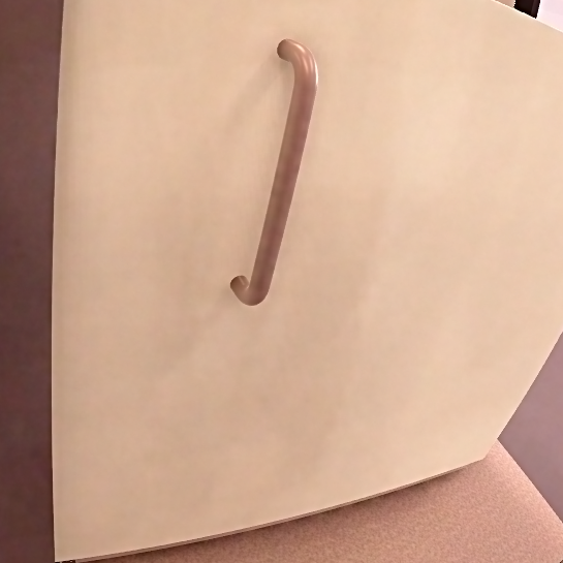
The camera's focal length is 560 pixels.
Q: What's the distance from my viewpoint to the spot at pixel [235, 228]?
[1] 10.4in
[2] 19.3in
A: [1] 10.4in
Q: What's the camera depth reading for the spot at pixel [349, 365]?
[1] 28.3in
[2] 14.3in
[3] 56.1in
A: [2] 14.3in
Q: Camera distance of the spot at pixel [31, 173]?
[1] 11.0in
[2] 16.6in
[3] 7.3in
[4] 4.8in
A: [3] 7.3in
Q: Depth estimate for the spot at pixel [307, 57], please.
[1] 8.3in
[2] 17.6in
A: [1] 8.3in
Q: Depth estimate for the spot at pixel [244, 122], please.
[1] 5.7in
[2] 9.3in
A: [2] 9.3in
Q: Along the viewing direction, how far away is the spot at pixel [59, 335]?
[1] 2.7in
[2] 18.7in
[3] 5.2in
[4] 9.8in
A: [4] 9.8in
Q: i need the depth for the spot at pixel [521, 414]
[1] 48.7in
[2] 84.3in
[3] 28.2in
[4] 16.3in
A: [3] 28.2in
